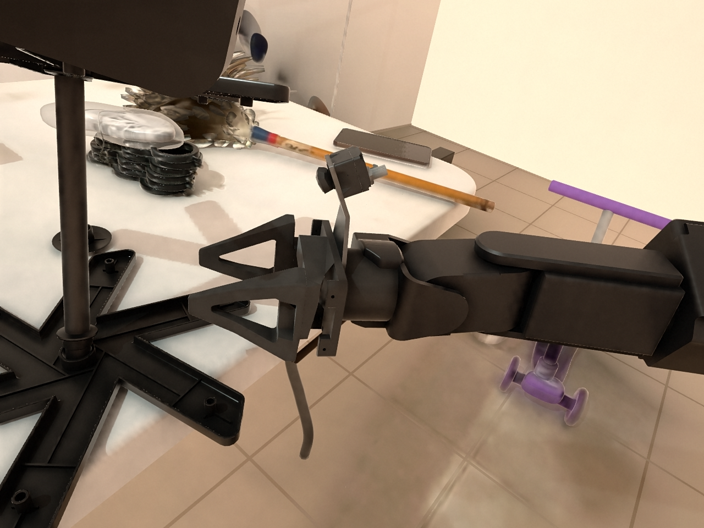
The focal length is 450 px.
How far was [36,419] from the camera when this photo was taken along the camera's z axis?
0.937ft

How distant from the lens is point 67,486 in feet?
0.810

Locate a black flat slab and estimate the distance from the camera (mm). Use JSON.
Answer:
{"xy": [394, 145], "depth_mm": 807}

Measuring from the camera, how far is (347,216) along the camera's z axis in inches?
12.20

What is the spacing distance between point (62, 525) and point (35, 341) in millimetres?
130

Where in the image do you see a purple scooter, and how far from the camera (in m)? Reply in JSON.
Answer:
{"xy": [546, 384], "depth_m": 1.258}

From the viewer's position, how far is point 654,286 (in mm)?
332

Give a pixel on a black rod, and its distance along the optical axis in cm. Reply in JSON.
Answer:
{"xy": [68, 145], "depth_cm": 27.6}

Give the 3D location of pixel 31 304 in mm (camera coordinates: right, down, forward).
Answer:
(-260, 33, 365)

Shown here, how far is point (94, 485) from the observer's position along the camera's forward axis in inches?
11.03

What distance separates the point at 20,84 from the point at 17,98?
3.10 inches

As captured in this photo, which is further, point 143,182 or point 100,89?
point 100,89

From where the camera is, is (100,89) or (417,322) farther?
(100,89)

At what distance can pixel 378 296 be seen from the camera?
13.03 inches

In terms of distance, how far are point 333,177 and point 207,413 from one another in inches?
7.01

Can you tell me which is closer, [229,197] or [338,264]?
[338,264]

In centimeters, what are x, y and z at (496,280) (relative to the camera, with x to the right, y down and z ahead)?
(10.9, 1.3, 34.1)

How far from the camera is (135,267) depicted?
425 millimetres

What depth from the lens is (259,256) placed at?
0.473 m

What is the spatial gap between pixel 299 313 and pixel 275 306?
124mm
